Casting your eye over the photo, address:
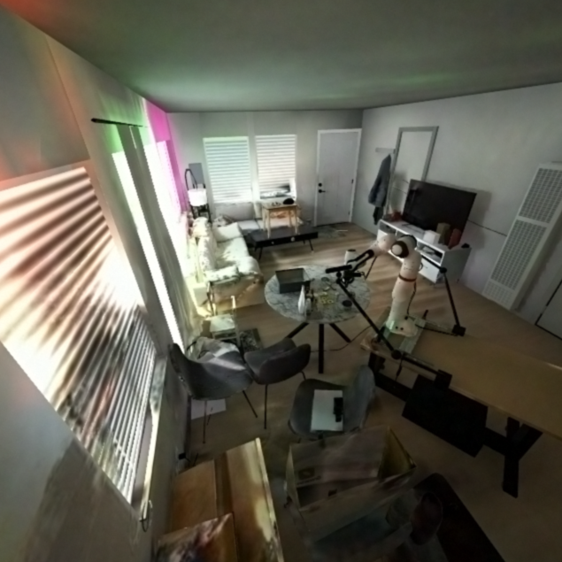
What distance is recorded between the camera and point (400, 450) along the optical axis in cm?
111.9

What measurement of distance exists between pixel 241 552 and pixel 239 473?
0.32 meters

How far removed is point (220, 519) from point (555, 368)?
86.63 inches

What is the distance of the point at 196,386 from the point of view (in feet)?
6.25

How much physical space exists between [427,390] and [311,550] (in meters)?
1.44

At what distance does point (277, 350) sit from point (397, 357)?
3.707 ft

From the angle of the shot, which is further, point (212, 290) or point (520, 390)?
point (212, 290)

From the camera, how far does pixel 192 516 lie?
4.222 ft

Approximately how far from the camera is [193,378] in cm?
195.8

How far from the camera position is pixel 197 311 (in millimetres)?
3042

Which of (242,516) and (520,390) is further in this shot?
(520,390)

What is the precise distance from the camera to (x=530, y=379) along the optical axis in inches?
63.46

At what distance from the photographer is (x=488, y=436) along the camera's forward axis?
1910mm

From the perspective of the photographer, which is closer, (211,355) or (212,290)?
(211,355)

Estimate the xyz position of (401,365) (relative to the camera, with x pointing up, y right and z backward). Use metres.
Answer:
(-0.593, 0.832, -1.763)

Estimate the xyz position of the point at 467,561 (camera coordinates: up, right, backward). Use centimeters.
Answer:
(-127.3, 84.4, -115.1)

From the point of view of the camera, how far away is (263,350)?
7.435 ft
